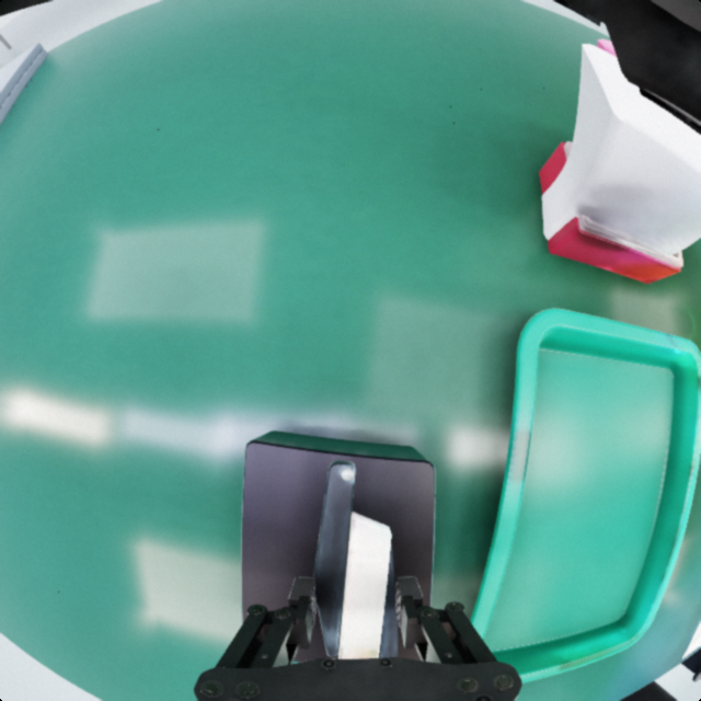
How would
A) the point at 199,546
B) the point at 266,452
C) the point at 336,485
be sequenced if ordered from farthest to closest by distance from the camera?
1. the point at 199,546
2. the point at 266,452
3. the point at 336,485

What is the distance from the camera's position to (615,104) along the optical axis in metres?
0.088

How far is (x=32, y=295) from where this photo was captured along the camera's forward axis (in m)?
0.212

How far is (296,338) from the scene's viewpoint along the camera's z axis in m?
0.207

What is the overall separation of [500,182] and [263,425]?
0.244 m

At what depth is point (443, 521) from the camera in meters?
0.193

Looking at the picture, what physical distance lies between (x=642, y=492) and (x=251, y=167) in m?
0.405

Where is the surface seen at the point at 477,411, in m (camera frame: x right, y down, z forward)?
(0.079, 0.038, 0.202)

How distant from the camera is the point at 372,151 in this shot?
22.5 centimetres

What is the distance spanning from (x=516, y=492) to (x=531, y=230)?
0.182 m

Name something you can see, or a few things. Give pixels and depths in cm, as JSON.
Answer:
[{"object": "red box", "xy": [609, 248], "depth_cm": 18.0}, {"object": "green tray", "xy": [594, 495], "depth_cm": 19.0}]

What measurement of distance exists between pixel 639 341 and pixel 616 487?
11.3 cm

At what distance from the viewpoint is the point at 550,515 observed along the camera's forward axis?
0.189 m

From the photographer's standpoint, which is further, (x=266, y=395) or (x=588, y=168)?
(x=266, y=395)

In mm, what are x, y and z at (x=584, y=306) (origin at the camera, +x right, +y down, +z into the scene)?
(174, -33, 210)

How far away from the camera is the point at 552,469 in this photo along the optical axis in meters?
0.194

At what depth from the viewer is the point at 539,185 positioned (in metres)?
0.223

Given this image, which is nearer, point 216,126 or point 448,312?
point 448,312
